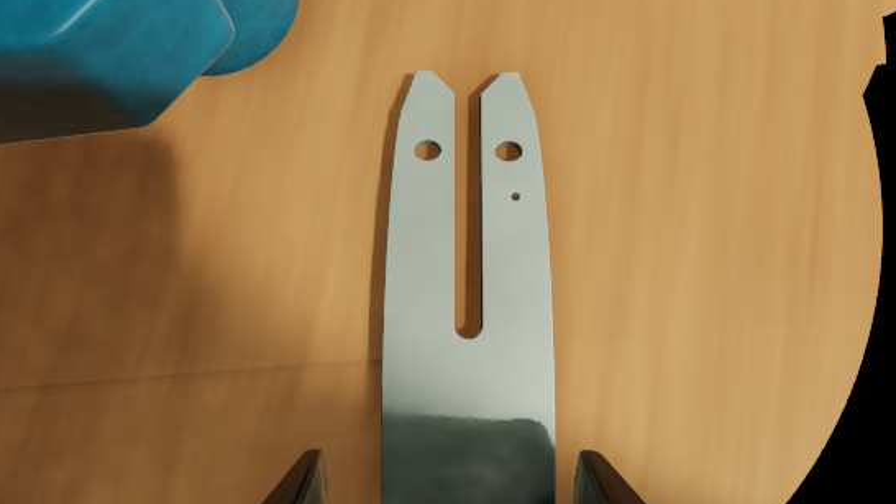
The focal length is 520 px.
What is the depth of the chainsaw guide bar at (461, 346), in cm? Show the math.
Physical size: about 3.9 cm
Opposite edges: (382, 346), (552, 346)
Size in the image = 552 - 382 = 170 px
Distance from the camera = focal length * physical size / size in the image = 520 * 3.9 / 170 = 11.9 cm
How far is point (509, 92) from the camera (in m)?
0.13
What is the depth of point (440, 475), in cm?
11.5
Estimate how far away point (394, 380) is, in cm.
11.9
